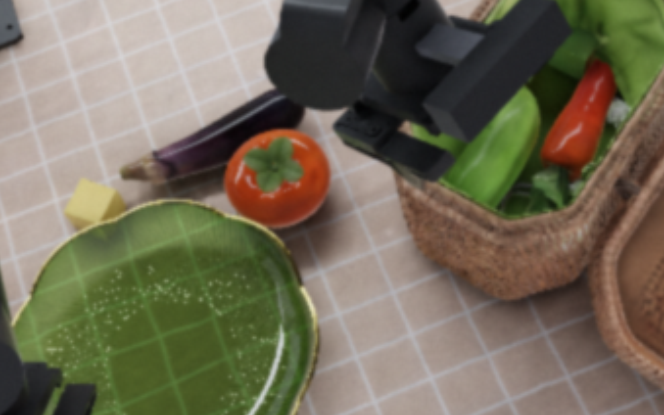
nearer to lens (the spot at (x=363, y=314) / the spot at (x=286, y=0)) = The spot at (x=286, y=0)
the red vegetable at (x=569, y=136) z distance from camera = 95cm
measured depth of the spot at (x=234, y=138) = 100cm
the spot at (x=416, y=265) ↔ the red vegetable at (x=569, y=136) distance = 16cm
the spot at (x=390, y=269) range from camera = 97cm
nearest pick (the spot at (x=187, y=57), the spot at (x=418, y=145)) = The spot at (x=418, y=145)
